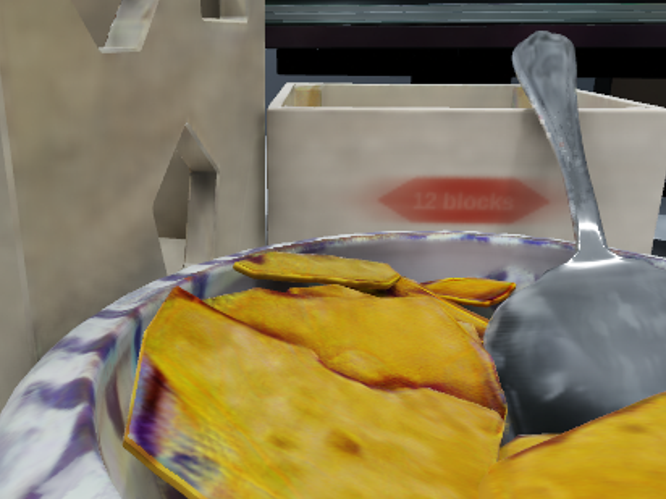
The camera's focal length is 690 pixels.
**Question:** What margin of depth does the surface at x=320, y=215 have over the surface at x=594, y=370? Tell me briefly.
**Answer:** It's 10.8 cm farther away.

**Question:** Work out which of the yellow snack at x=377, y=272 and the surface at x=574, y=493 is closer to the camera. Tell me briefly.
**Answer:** That would be the surface at x=574, y=493.

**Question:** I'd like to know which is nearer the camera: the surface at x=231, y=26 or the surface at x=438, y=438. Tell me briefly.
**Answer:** Closer: the surface at x=438, y=438

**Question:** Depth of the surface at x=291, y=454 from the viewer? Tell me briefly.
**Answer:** About 8.6 cm from the camera.

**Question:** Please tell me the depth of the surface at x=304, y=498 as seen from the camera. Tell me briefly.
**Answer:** About 7.8 cm.

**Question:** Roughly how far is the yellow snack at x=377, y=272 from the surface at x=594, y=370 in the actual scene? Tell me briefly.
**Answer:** Looks like 4.9 cm.

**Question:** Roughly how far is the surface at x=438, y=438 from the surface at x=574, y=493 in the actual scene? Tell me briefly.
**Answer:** Best guess: 2.1 cm.

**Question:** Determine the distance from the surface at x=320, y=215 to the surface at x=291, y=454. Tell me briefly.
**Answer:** My estimate is 15.5 cm.

